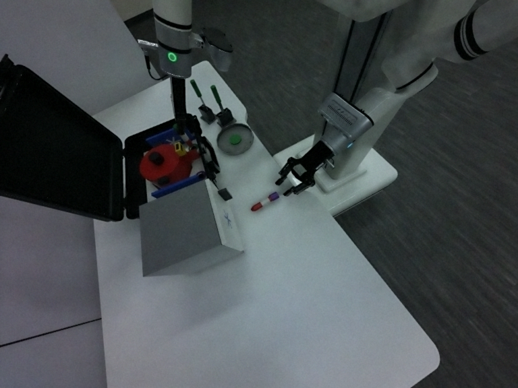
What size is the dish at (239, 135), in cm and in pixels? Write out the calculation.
Real span ≈ 12.9 cm
Edges: (216, 139), (253, 139)
Span in the image = 253 - 216 = 37 px
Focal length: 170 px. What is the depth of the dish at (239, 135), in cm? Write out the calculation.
Distance = focal length * real span / span in the image = 170 * 12.9 / 37 = 59.3 cm
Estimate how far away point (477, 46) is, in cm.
22.7
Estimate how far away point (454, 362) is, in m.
0.795
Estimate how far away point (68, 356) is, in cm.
33.7
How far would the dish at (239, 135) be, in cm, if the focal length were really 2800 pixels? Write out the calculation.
Distance = focal length * real span / span in the image = 2800 * 12.9 / 37 = 976.2 cm
